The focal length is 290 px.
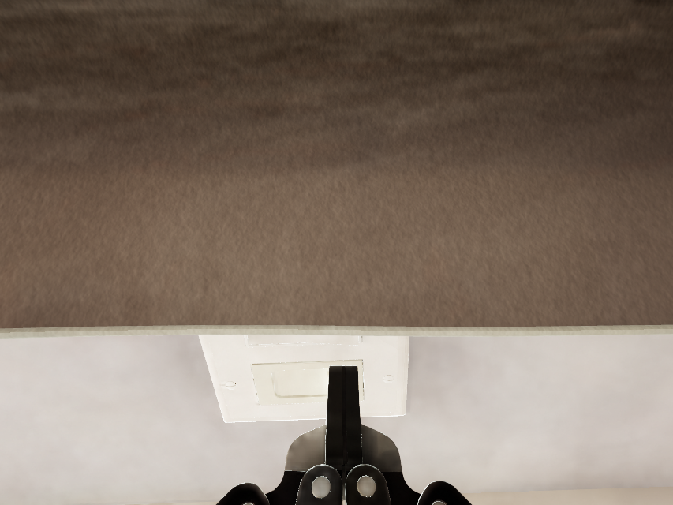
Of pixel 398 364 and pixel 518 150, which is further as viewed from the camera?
pixel 398 364

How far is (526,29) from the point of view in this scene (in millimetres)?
112

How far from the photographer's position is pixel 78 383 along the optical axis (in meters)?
0.19

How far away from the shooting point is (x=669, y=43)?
0.11 meters

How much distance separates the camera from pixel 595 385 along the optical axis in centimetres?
18.6

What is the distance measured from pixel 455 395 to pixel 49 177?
23.9cm

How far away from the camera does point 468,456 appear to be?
0.704 feet

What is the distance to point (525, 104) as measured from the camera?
4.69 inches

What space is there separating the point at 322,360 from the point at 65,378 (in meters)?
0.16

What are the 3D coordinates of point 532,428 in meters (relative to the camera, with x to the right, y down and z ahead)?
(0.139, 0.124, 0.202)

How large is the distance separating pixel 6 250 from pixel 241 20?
119mm

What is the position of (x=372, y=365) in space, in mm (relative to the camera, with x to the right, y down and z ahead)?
(22, 68, 174)

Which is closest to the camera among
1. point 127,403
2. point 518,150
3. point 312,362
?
point 518,150

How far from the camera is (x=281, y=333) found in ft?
0.32

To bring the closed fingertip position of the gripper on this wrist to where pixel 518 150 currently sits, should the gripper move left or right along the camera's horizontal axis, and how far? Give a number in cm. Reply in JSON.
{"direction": "right", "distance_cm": 7.1}

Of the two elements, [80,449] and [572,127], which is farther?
[80,449]

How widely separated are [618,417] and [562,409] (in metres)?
0.04

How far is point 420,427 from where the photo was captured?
0.20 metres

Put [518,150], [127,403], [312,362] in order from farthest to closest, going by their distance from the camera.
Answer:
[127,403], [312,362], [518,150]

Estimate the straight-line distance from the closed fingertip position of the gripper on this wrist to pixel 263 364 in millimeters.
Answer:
69

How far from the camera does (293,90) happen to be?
0.12m

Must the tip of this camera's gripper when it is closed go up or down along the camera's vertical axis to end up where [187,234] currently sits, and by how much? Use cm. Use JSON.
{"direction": "up", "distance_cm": 6.2}

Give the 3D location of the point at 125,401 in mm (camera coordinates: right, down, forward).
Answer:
(-139, 98, 196)

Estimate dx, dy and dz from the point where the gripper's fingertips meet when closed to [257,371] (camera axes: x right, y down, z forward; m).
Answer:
(-0.050, 0.016, 0.051)

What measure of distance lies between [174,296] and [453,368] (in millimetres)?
162

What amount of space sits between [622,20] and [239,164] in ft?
0.52

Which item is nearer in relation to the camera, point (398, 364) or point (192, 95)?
point (192, 95)
